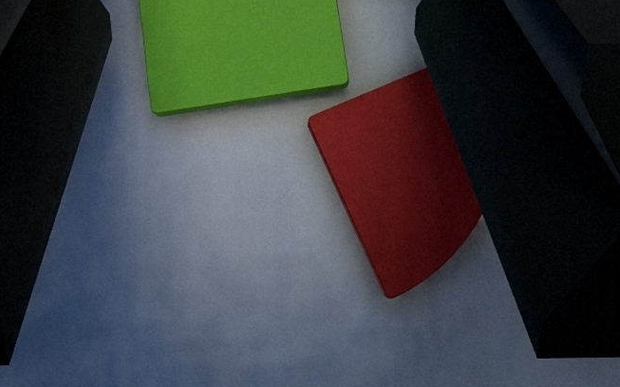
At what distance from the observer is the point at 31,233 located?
0.225 feet

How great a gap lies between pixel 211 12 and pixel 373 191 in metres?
0.03

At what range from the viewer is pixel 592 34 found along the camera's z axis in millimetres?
53

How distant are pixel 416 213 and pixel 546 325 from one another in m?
0.07

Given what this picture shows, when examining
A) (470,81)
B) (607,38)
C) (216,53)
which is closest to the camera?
(607,38)

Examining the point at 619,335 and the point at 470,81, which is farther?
the point at 470,81

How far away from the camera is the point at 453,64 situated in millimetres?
91

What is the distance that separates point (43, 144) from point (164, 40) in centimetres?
5.5

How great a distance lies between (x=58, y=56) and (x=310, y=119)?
0.05 m

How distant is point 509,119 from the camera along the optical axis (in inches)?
3.02

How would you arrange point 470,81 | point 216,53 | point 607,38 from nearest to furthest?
point 607,38 < point 470,81 < point 216,53

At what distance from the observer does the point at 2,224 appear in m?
0.07

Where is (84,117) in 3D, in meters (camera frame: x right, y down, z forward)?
(-0.021, -0.007, 0.089)

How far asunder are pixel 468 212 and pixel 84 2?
0.183 ft

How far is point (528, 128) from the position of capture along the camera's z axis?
0.241ft

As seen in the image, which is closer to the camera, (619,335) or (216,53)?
(619,335)

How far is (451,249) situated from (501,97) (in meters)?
0.05

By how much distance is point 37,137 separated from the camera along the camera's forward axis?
0.08 m

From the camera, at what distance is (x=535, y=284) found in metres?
0.06

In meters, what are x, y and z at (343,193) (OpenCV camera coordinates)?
(0.004, 0.000, 0.126)

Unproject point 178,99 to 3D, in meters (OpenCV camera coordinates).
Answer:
(-0.017, -0.012, 0.127)

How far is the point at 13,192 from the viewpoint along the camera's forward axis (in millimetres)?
69
